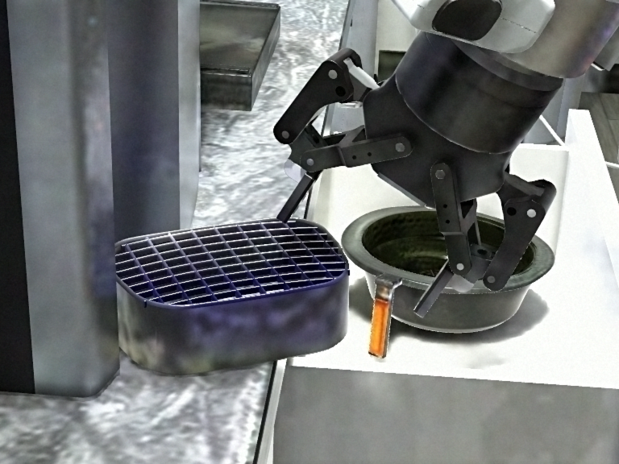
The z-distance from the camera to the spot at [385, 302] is 1087 millimeters.
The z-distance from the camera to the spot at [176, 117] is 807 millimeters.
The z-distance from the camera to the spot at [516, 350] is 1131 millimeters.
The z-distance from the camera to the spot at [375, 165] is 705 millimeters.
